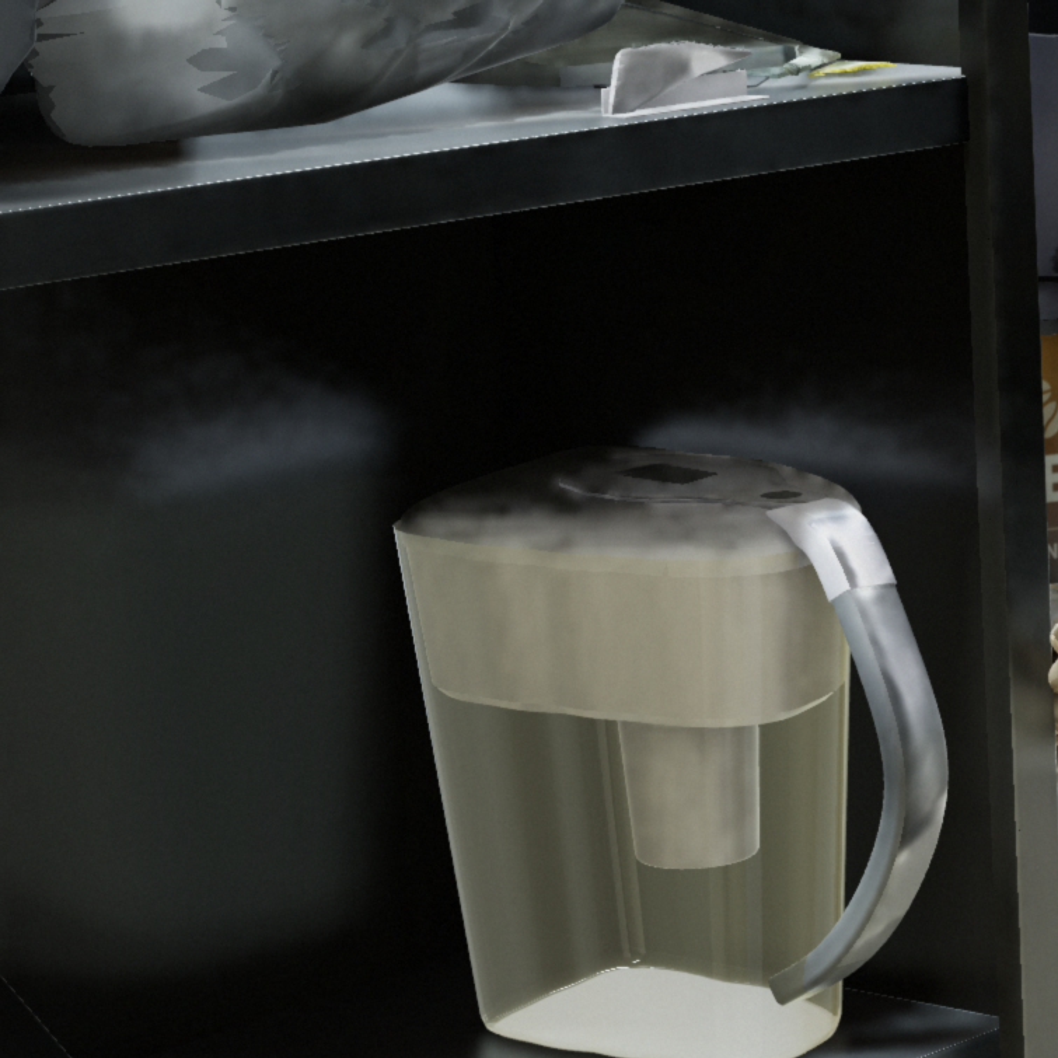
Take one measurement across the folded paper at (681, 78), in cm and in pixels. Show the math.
Physical size ≈ 2.7 cm
Edge pixels: (676, 40), (686, 110)
Size in pixels = √((686 − 676)² + (110 − 40)²) = 71 px
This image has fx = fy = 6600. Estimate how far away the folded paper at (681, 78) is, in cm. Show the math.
Distance = focal length × physical size / size in pixels = 6600 × 2.7 / 71 = 251.0 cm
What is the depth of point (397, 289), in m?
2.861
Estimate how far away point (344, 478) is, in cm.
285.0
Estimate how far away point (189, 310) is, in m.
2.773
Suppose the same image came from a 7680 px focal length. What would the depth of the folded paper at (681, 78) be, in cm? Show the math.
Distance = focal length × physical size / size in pixels = 7680 × 2.7 / 71 = 292.1 cm
